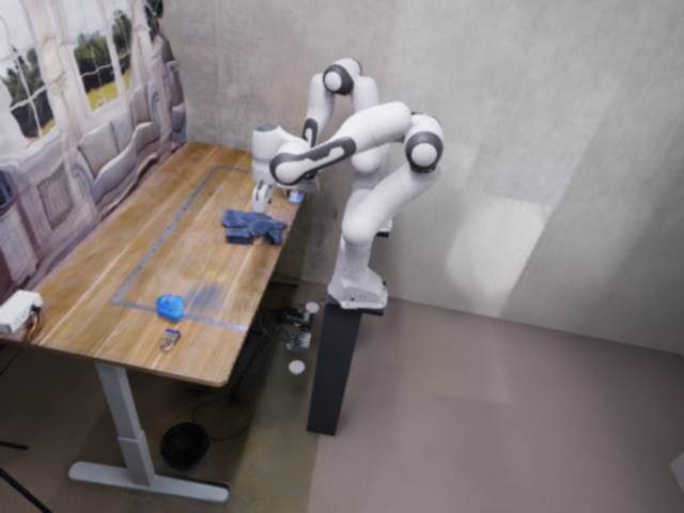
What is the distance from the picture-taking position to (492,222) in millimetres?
2546

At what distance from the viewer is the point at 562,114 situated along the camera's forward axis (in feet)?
7.026

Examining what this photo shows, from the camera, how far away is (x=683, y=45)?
190.2cm

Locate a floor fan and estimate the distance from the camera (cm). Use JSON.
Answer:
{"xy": [197, 439], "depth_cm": 197.5}

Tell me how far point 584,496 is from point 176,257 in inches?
83.57

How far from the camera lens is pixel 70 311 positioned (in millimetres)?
1446

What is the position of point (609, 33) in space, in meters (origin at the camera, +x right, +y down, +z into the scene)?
(1.147, -0.954, 1.915)

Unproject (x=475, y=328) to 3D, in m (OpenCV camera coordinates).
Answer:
(0.853, 0.463, 2.867)

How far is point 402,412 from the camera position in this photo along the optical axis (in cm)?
231.7

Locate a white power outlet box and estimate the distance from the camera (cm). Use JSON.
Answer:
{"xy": [26, 304], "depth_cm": 138.6}

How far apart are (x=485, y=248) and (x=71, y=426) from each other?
2325mm

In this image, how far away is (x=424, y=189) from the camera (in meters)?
1.333

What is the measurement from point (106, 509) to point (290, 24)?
87.57 inches

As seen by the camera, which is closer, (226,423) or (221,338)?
(221,338)

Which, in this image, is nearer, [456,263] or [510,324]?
[456,263]

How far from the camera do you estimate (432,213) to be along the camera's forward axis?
256.6 cm

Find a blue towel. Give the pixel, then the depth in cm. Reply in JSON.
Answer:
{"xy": [242, 229], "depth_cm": 184.3}

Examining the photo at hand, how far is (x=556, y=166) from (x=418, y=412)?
1.455m

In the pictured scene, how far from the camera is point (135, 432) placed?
1604 millimetres

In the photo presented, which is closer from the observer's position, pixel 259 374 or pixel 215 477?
pixel 215 477
